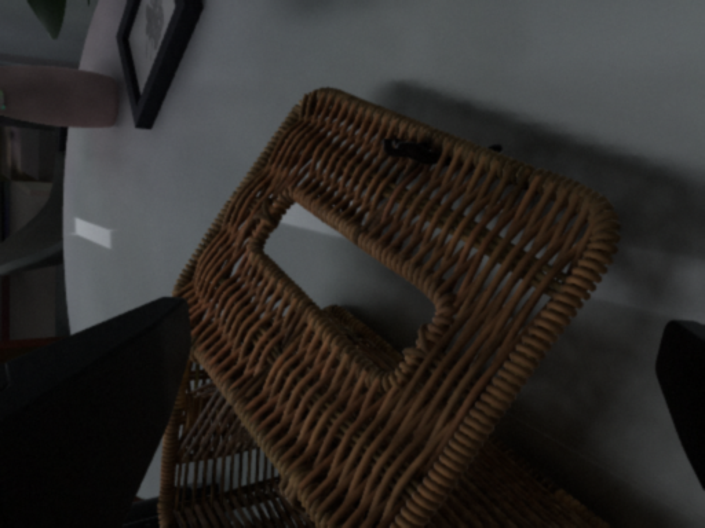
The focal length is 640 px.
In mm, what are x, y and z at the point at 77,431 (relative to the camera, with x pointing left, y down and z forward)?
(33, 20, 77)

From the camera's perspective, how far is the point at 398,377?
0.660ft

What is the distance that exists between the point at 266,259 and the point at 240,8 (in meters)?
0.253

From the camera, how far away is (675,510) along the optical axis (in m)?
0.207

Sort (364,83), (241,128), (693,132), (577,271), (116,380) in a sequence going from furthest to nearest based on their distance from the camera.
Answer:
(241,128), (364,83), (693,132), (577,271), (116,380)

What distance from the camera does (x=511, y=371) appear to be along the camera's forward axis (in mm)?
179

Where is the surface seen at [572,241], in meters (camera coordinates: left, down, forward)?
(-0.063, -0.007, 0.186)

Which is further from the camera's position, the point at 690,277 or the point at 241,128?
the point at 241,128

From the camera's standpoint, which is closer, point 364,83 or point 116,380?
point 116,380

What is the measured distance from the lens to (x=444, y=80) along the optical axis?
0.939 ft

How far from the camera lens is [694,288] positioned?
199 mm

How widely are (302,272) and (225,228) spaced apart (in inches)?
3.88

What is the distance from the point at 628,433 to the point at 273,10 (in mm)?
326

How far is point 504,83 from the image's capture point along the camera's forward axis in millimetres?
258

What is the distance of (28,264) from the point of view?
1.331m

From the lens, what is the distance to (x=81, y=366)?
0.078 m

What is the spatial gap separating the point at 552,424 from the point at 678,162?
106 mm
